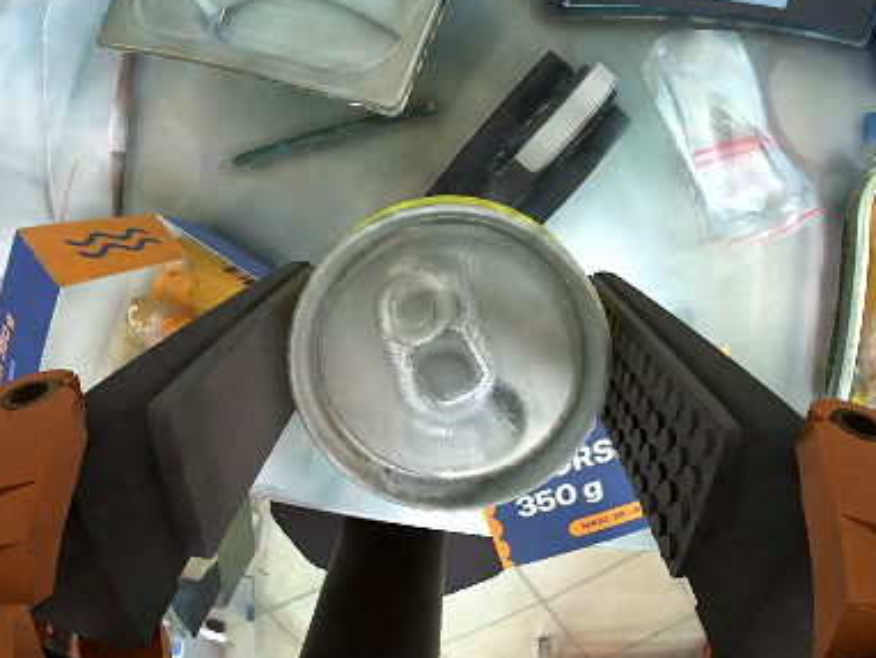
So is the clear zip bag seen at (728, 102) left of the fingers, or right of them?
Right.
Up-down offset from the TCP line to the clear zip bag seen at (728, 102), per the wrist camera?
Up 8.1 centimetres.
